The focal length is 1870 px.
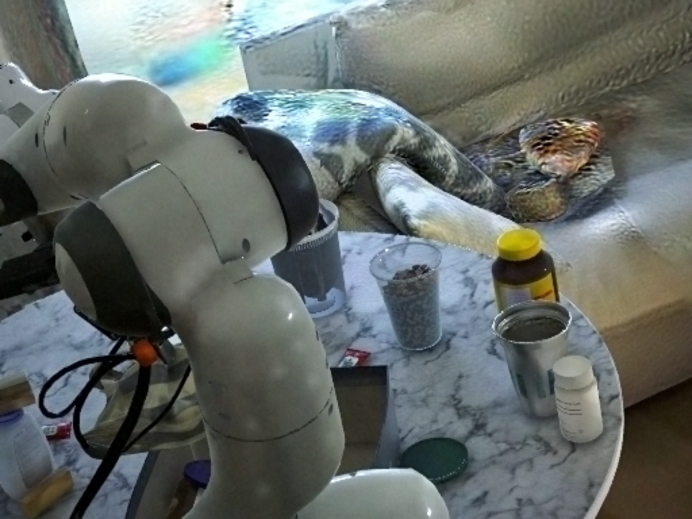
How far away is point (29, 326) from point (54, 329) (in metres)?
0.05

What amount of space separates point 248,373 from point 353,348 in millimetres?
1115

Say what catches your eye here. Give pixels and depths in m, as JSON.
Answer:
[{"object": "light brown block", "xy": [12, 387], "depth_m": 2.314}, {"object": "silver metal cup", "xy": [534, 334], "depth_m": 2.353}, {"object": "white bottle", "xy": [585, 427], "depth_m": 2.258}]

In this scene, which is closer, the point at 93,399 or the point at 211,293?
the point at 211,293

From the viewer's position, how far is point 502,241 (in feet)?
7.88

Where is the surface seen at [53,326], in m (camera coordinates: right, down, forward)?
(-0.429, 0.098, 2.745)

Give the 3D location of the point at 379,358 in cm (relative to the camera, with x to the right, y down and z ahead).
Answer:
(4.4, 13.3, 251.3)

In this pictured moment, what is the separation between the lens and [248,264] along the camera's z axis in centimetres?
148.2

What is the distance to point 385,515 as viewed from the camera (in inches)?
62.74

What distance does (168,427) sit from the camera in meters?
1.96

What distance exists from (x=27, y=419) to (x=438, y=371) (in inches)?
21.13

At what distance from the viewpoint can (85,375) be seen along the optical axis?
261.3 cm

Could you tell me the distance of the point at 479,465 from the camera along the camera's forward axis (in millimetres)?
2272

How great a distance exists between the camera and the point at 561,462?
7.370 ft

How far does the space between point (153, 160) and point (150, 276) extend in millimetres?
107

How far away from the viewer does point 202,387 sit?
1.47 meters

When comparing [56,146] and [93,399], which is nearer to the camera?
[56,146]

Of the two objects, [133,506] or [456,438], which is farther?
[456,438]
